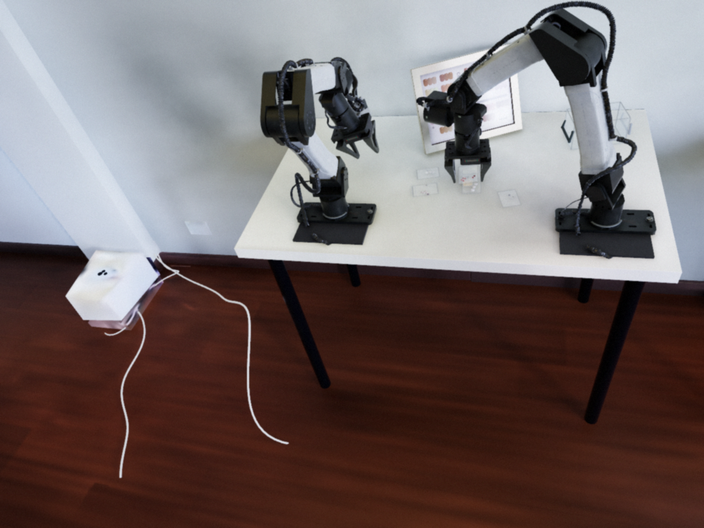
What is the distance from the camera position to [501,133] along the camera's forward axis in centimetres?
143.3

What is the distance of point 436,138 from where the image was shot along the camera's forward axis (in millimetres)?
1426

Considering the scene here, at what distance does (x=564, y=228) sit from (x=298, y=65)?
0.66 meters

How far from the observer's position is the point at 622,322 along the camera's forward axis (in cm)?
123.3

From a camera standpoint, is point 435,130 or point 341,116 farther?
point 435,130

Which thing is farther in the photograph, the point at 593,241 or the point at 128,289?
the point at 128,289

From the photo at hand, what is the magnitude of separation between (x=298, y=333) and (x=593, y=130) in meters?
1.01

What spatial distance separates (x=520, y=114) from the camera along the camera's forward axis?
4.649 ft

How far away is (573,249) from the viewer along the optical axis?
110.9 cm

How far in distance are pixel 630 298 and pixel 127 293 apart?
187.6 centimetres

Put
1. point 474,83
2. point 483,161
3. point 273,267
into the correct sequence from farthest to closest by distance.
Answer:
1. point 273,267
2. point 483,161
3. point 474,83

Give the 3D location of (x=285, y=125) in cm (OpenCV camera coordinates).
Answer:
(-12.1, -25.2, 94.3)

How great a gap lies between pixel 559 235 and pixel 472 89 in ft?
1.21

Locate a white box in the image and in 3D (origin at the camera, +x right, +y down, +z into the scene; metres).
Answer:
(114, 291), at (-0.980, 0.112, 2.137)

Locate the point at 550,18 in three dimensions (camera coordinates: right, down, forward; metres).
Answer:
(0.364, -0.449, 0.949)

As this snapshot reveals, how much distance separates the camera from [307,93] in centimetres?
97.9

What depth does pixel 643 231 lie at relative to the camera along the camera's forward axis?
3.601 ft

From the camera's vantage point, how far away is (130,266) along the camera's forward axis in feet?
7.36
